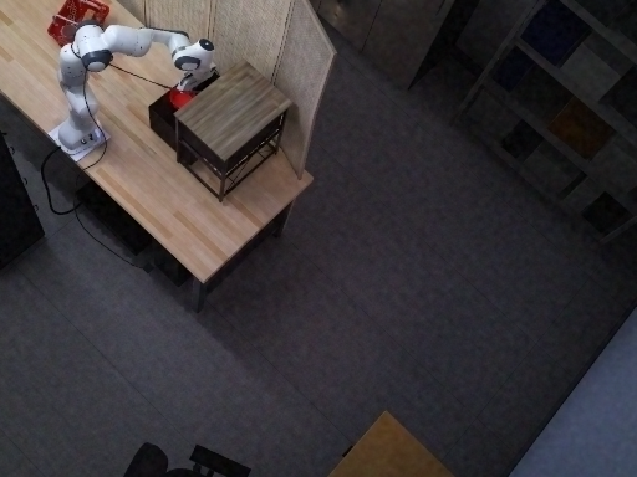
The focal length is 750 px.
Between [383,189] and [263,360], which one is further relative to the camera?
[383,189]

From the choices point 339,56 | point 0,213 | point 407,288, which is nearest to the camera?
point 0,213

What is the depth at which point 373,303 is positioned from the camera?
4362 mm

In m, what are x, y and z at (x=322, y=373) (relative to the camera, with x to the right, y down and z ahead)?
(0.024, 0.748, 4.160)

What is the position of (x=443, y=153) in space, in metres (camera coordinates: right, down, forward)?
(0.802, -0.547, 4.818)

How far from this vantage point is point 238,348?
13.536 ft

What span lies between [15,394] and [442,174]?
2782mm

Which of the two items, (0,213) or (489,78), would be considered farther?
(489,78)

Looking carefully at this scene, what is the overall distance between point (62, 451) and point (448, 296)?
2289mm

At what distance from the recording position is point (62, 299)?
4052mm

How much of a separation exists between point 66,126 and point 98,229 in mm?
905

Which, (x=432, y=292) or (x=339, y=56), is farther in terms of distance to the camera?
(x=339, y=56)

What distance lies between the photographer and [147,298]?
413.6cm

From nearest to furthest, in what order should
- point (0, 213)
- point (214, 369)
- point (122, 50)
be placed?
point (122, 50), point (0, 213), point (214, 369)

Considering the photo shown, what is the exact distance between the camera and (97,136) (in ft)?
11.63

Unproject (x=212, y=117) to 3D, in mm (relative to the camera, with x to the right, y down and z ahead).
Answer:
(-453, -516, 3198)

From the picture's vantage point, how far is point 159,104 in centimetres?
349.7

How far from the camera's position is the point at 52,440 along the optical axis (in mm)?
3789

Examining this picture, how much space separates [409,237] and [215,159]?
1656 mm

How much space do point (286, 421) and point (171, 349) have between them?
2.410 feet

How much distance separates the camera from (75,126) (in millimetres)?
3436

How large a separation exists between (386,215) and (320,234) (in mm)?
436

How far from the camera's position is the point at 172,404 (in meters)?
3.96
